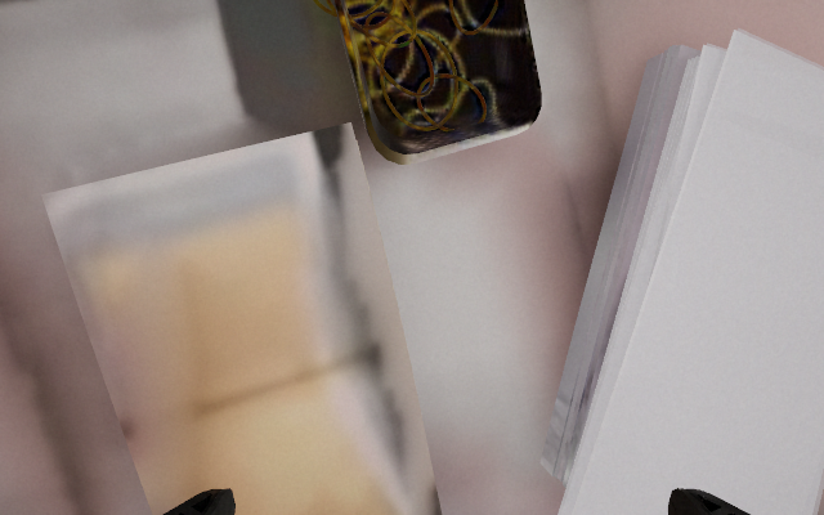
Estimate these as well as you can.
What is the depth gap between the gripper fingertips and the flat package at <693, 116>, along the approach direction only? Measure in mm. Answer: 92
For the gripper to line up with the flat package at <693, 116>, what vertical move in the gripper's own frame is needed? Measure in mm. Use signs: + is up. Answer: +60
Estimate the sideways and vertical offset of pixel <349, 36> from the gripper's line of sight. Measure in mm. Positive means right and up. Answer: (-28, +86)
In the gripper's own frame, what is the left/right and up/down move toward pixel <152, 323>? Measure in mm. Use signs: + is right and up. Answer: (-87, +8)
Is the flat package at <693, 116> left or right of the robot hand? Answer: right
